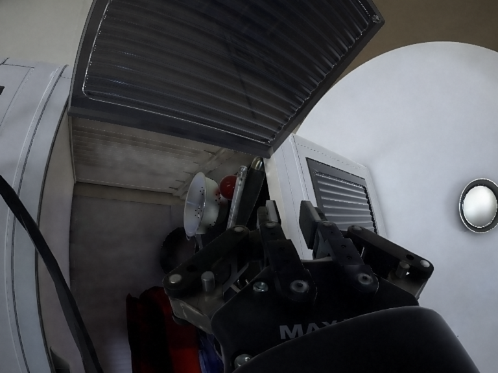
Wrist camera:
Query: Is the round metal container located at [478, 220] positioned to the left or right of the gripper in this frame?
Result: right
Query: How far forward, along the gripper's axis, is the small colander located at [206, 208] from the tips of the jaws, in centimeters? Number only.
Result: 11.9
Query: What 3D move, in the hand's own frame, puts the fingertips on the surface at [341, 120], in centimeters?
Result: 21.3 to the right, 7.1 up, 38.1 forward
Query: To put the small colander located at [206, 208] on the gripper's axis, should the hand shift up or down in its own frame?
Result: down
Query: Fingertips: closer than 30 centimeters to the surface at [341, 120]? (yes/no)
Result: no
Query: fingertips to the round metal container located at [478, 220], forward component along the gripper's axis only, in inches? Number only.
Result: 1.8
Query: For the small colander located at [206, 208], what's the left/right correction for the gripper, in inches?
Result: 3.4 to the left
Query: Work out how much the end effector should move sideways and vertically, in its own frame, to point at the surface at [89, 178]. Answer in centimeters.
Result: 30.4 to the left, 1.2 down
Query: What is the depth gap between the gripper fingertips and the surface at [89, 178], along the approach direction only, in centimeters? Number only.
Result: 15.1
